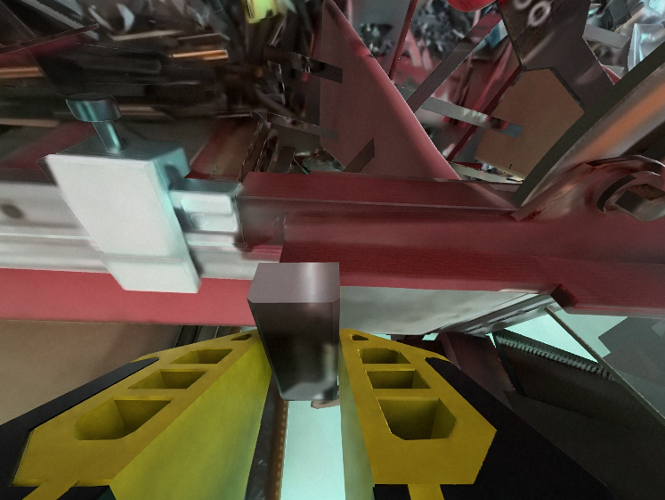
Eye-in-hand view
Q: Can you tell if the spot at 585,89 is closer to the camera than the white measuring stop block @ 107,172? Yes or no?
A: No.
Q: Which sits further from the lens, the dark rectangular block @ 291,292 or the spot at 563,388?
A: Farther: the spot at 563,388
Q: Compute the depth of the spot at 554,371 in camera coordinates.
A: Somewhere near 20.1 centimetres.
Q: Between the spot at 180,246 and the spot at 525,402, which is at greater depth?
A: The spot at 525,402 is the more distant one.
